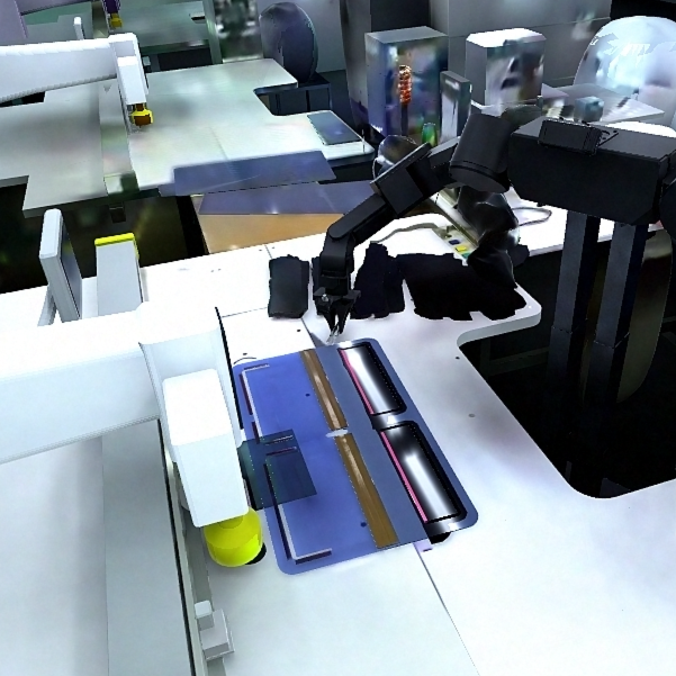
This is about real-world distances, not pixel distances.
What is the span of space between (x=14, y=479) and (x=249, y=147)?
77.86 inches

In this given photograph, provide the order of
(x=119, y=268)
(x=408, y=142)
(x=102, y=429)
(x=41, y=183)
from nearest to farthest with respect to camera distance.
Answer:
(x=102, y=429) → (x=119, y=268) → (x=408, y=142) → (x=41, y=183)

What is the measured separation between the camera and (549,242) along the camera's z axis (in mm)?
2071

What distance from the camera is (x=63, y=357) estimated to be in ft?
3.438

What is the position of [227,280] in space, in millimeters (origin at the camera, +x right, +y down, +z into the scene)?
(-311, -162, 1995)

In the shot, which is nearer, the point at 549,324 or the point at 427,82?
the point at 427,82

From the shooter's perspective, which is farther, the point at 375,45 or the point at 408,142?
the point at 375,45

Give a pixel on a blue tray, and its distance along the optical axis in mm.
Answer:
[326,483], 1298 mm

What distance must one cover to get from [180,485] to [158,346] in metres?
0.364

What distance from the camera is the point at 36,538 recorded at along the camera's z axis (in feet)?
4.078

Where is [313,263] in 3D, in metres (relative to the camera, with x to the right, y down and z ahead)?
(-0.071, -0.213, 2.026)

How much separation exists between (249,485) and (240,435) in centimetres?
14.6

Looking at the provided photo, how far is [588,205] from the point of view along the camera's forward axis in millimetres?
1162

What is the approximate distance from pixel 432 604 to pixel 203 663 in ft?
1.148

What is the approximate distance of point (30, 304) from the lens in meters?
1.958

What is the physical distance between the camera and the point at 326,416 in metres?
1.457

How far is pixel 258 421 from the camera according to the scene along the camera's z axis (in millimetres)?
1467

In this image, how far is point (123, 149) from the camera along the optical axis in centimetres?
285.9
